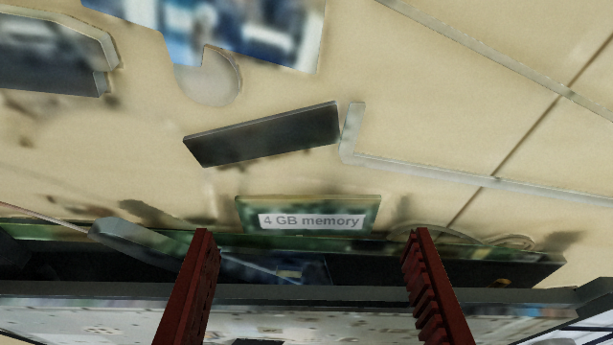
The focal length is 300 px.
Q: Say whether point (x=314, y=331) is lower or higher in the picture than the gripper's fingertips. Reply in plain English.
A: In the picture, point (x=314, y=331) appears lower than the gripper's fingertips.
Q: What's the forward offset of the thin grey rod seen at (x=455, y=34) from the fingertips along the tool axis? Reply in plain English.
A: 2.3 cm ahead.
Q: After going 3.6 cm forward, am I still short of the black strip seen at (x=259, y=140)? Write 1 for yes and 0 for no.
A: 0
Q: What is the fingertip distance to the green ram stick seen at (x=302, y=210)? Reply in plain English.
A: It measures 2.3 cm.
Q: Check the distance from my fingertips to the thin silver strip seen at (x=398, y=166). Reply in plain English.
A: That's about 4.9 cm.
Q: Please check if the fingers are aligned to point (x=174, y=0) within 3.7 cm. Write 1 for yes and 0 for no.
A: 0
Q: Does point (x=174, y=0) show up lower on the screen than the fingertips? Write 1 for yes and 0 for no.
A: 0.
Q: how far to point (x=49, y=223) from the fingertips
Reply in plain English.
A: roughly 13.6 cm
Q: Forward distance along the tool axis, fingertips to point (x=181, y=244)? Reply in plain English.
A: 1.1 cm ahead.
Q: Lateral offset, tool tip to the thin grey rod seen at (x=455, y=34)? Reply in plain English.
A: From here, 4.1 cm to the right.
